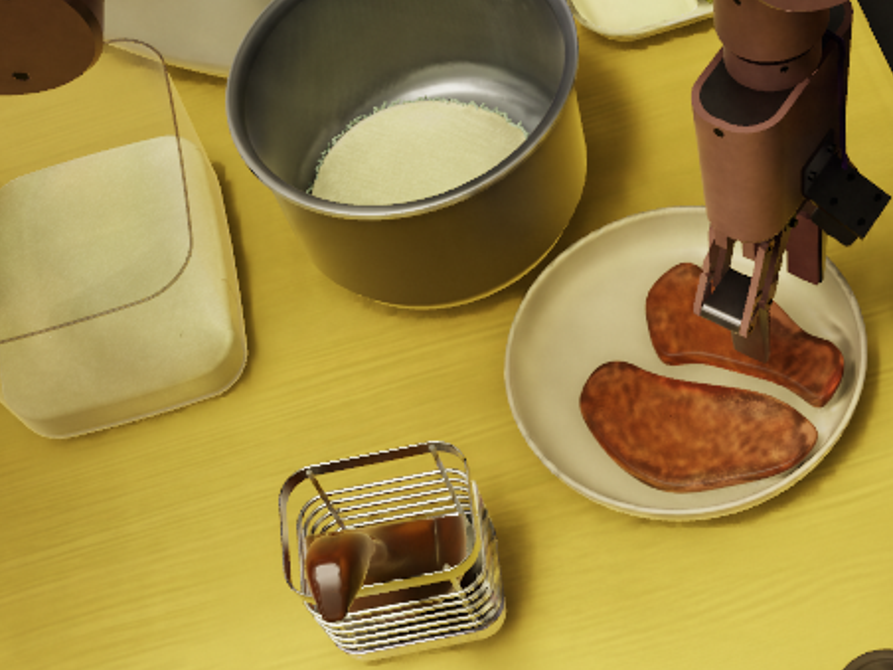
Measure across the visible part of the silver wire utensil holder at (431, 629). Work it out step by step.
Actual size ≈ 11.2 cm
Edges: (369, 452), (409, 652)
Size in pixels = √((409 − 369)² + (652 − 452)²) = 204 px
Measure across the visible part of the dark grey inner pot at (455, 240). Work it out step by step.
Actual size ≈ 19.8 cm
Edges: (231, 135), (578, 110)
Size in pixels = √((578 − 231)² + (135 − 110)²) = 348 px
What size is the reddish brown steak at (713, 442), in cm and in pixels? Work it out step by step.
Actual size ≈ 12.9 cm
Edges: (581, 412), (799, 462)
Size in pixels = √((799 − 581)² + (462 − 412)²) = 224 px
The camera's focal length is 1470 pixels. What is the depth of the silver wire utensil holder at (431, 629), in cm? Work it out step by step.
Distance from the camera = focal length × actual size ÷ size in pixels = 1470 × 11.2 ÷ 204 = 80.7 cm
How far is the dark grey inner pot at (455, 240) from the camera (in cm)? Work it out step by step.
Distance from the camera = focal length × actual size ÷ size in pixels = 1470 × 19.8 ÷ 348 = 83.6 cm
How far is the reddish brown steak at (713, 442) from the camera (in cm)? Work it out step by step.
Distance from the camera = focal length × actual size ÷ size in pixels = 1470 × 12.9 ÷ 224 = 84.7 cm
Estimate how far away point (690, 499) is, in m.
0.821
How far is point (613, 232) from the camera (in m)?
0.880
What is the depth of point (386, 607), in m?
0.745
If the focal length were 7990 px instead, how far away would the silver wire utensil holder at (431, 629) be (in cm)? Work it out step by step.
Distance from the camera = focal length × actual size ÷ size in pixels = 7990 × 11.2 ÷ 204 = 438.7 cm
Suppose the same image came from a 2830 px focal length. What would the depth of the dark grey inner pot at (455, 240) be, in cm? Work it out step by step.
Distance from the camera = focal length × actual size ÷ size in pixels = 2830 × 19.8 ÷ 348 = 161.0 cm
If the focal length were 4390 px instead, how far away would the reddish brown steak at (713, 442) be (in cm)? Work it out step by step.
Distance from the camera = focal length × actual size ÷ size in pixels = 4390 × 12.9 ÷ 224 = 252.8 cm
